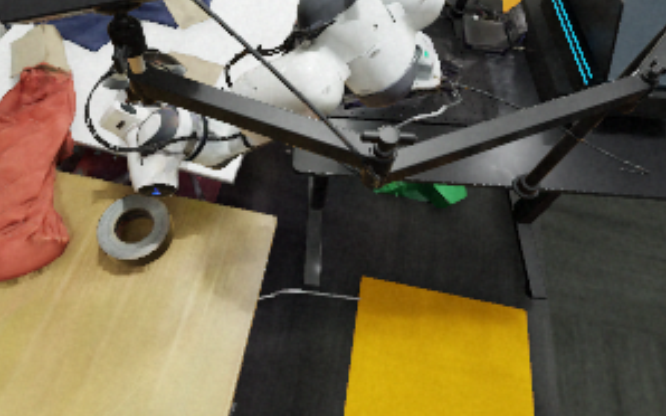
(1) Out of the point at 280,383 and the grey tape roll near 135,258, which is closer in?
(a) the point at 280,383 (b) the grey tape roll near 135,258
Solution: b
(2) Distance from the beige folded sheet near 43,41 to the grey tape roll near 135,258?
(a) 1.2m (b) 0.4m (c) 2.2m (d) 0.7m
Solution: d
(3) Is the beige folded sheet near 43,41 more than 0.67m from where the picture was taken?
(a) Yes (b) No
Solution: a
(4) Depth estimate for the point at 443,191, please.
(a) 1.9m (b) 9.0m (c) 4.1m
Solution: a
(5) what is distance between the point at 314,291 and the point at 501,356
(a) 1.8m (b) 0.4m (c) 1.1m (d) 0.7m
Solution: d
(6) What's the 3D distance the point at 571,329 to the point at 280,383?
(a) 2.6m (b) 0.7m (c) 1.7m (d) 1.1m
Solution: d
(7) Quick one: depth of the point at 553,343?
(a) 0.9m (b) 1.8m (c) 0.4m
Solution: b
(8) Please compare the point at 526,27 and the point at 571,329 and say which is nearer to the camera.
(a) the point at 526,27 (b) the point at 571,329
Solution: a
